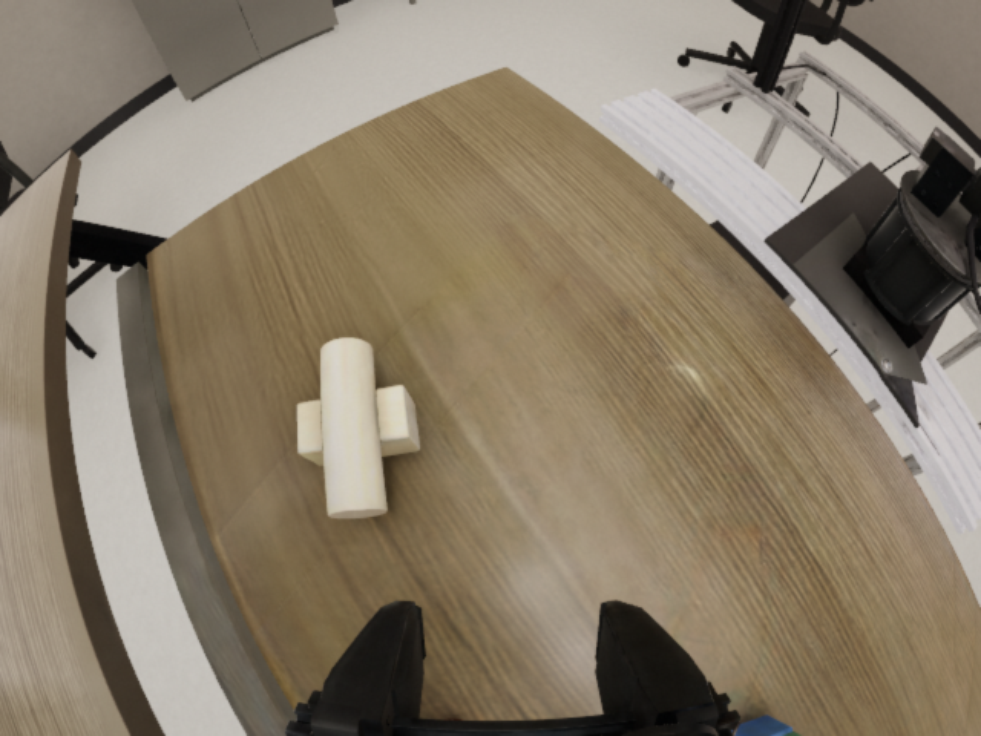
I'd like to know the width of the plain cylinder.
Answer: Around 2.8 cm
Depth to the plain block @ [400, 404], please.
Answer: Around 22.8 cm
I need the actual distance from the plain block @ [400, 404] to the plain cylinder @ [354, 465], not the on-screen one.
Answer: Around 4.1 cm
